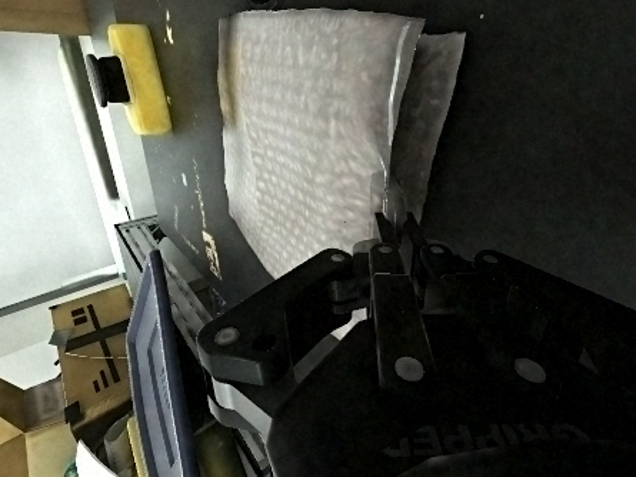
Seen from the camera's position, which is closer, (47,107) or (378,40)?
(378,40)

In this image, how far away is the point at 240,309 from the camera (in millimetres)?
97

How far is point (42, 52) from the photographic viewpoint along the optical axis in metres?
0.891

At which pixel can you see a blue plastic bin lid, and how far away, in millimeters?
(149, 320), 600 millimeters

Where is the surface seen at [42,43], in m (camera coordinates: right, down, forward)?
(-0.729, -0.539, 0.883)

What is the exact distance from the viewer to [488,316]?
0.084 m

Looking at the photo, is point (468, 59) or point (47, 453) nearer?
point (468, 59)

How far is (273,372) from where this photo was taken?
84 millimetres

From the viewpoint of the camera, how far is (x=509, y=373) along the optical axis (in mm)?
69

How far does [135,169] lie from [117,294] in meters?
0.362

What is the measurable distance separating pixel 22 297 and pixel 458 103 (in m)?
1.381

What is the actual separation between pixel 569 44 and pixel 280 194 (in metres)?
0.182

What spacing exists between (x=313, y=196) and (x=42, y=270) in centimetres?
124.8

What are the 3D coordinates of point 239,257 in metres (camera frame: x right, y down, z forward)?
(-0.098, 0.019, 0.452)

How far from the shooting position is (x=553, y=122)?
0.122 metres

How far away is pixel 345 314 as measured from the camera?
12.7 cm

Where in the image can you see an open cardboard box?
(10, 452)

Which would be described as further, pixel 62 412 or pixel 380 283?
pixel 62 412

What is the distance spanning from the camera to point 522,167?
0.137 meters
